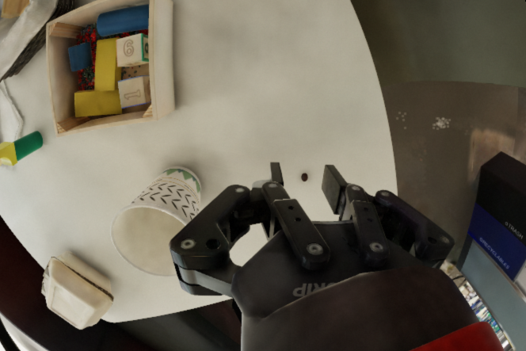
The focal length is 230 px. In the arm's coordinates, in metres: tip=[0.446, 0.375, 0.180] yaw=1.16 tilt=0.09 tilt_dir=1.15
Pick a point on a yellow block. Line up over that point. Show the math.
Yellow block: at (90, 105)
Spot straight below the gripper: (278, 139)
Offset right in the image ≈ -0.219 m
Offset up in the image ≈ 0.058 m
Image right, in the arm's axes = (cos(yaw), sin(yaw)) = (cos(1.16), sin(1.16)) = (0.399, 0.917)
Image up, in the arm's axes = (-sin(yaw), cos(yaw)) = (-0.917, 0.399)
Move = offset right · image right + offset up · image up = -0.219 · (0.399, 0.917) + 0.058 · (-0.917, 0.399) = (-0.141, -0.178) m
Target = tip + move = (0.446, 0.375) + (-0.141, -0.178) = (0.305, 0.197) m
Length of the move = √((-0.141)² + (-0.178)²) = 0.227 m
Lined up to begin with (within 0.02 m)? 0.227 ≥ 0.02, so no
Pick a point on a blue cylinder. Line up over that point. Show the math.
Blue cylinder: at (131, 16)
Spot straight below the gripper: (278, 139)
Offset right in the image ≈ -0.157 m
Offset up in the image ≈ 0.147 m
Image right, in the arm's axes = (cos(yaw), sin(yaw)) = (cos(1.16), sin(1.16)) = (0.399, 0.917)
Image up, in the arm's axes = (-sin(yaw), cos(yaw)) = (-0.917, 0.399)
Move = offset right · image right + offset up · image up = -0.157 · (0.399, 0.917) + 0.147 · (-0.917, 0.399) = (-0.197, -0.085) m
Target = tip + move = (0.446, 0.375) + (-0.197, -0.085) = (0.249, 0.290) m
Length of the move = √((-0.197)² + (-0.085)²) = 0.215 m
Lined up to begin with (within 0.02 m)? 0.215 ≥ 0.02, so no
